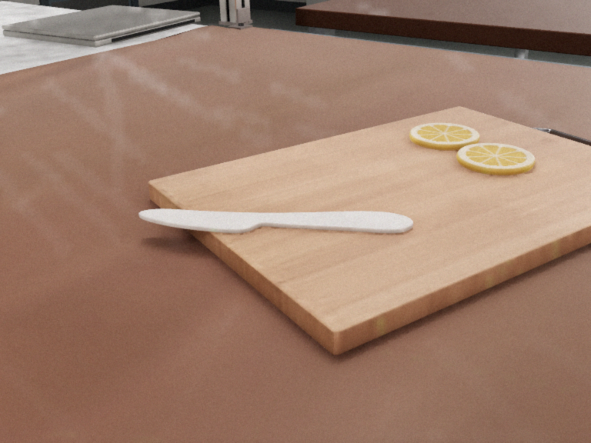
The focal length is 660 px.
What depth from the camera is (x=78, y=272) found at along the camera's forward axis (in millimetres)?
407

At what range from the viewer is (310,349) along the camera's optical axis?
334mm

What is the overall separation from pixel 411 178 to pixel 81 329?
262 millimetres

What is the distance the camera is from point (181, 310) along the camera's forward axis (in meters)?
0.368

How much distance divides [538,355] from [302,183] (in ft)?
0.723

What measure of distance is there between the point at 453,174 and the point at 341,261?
0.160 m

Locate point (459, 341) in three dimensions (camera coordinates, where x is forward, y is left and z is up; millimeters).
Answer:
(337, -83, -61)

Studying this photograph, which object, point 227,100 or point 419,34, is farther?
point 419,34

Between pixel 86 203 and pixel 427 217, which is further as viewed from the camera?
pixel 86 203

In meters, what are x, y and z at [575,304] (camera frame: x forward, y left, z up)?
(0.366, -0.155, -0.046)

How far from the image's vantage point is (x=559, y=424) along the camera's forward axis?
0.283 meters

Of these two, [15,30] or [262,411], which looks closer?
[262,411]

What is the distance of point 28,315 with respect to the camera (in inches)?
14.40

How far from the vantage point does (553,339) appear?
0.337 m

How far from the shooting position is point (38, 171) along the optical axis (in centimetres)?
56.3

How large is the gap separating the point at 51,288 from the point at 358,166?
0.805 feet

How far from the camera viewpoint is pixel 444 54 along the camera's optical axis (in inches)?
37.07
